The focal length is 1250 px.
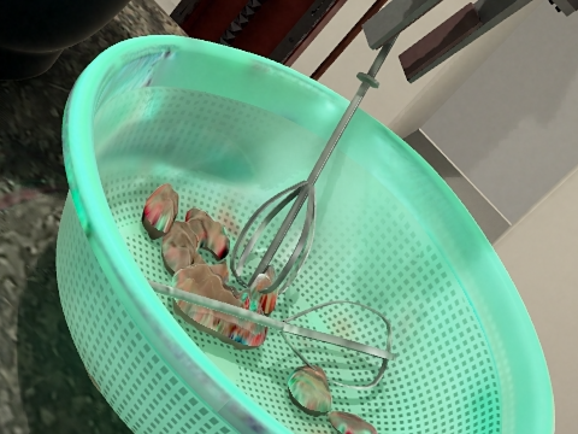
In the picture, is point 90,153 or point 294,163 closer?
point 90,153

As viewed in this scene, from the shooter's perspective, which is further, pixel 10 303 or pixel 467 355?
pixel 467 355

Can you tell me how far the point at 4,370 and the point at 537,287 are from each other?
190.2 centimetres

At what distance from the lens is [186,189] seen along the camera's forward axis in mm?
722

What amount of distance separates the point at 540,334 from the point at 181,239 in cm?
180.5

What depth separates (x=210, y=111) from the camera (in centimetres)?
70.6

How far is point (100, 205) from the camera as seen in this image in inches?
20.43

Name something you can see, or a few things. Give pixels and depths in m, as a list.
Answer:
- metal beater (305, 186): 0.716 m

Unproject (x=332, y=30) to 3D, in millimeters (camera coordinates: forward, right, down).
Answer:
(2524, 89, -376)

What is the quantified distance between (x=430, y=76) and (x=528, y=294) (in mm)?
467

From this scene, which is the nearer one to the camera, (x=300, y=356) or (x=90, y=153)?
(x=90, y=153)

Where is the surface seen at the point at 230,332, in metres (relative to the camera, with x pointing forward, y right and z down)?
(0.669, -0.031, 0.062)

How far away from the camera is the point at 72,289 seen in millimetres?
564

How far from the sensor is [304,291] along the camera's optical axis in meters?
0.745

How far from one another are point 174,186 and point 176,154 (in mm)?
19

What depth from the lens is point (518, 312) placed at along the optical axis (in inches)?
27.50

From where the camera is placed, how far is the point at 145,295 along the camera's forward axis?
499mm

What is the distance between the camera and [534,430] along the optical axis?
632 millimetres
